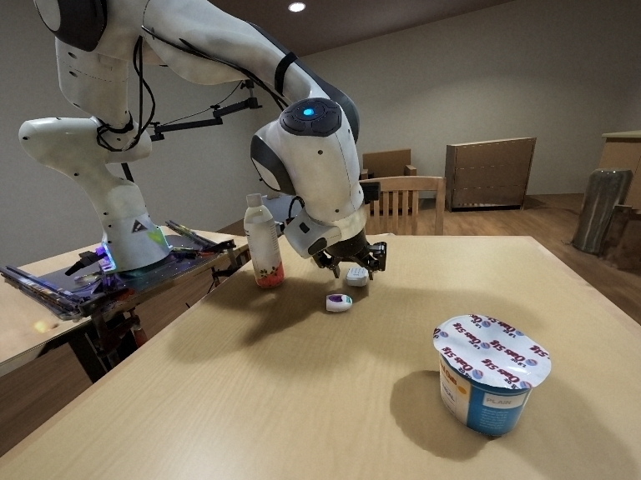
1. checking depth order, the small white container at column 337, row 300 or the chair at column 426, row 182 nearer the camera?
The small white container, I think.
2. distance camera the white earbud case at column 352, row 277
It's about 522 mm away.
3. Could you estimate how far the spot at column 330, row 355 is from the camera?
The camera is 362 mm from the spot at column 330, row 355.
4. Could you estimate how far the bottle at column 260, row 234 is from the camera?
Estimated at 511 mm.
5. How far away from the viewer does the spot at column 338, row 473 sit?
I'd say 231 mm.
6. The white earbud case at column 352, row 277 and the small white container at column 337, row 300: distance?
Around 86 mm.
